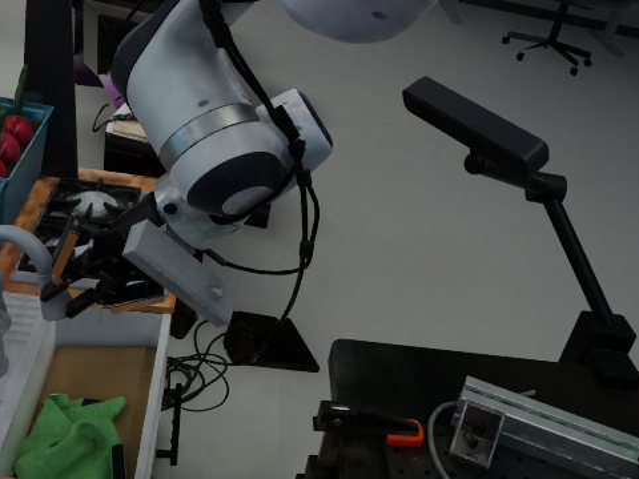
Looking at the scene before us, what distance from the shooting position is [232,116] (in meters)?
0.63

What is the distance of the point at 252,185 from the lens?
634 mm

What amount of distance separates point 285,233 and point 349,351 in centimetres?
162.6

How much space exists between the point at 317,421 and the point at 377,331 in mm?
1398

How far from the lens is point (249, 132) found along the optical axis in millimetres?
631

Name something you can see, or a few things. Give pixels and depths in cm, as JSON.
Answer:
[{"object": "toy radish", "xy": [8, 144], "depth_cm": 109.6}]

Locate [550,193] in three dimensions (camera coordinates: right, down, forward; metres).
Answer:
(0.292, -0.058, 0.935)

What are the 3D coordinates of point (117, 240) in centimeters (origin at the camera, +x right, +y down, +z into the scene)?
(-20.6, 0.1, 76.8)

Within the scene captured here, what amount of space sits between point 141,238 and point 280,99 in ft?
0.60

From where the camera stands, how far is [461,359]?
2.872 ft

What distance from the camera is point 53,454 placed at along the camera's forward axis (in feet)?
2.92

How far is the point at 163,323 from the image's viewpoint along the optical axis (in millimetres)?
1087

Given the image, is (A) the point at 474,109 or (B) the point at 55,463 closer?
(A) the point at 474,109

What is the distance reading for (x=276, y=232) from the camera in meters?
2.46

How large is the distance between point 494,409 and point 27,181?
80.0 cm

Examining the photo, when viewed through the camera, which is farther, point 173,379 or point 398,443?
point 173,379

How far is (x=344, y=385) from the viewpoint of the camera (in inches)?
31.47

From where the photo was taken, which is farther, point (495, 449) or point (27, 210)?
point (27, 210)
